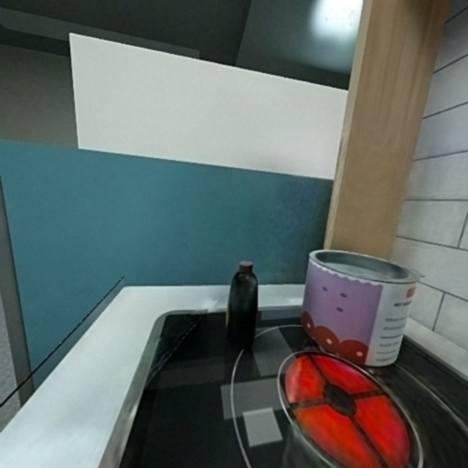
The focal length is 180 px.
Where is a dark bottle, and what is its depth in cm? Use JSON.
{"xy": [245, 315], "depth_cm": 11.0}
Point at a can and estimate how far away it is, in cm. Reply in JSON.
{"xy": [353, 286], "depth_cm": 10.7}
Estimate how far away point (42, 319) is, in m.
0.219
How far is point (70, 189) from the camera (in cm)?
19.8
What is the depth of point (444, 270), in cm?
14.8
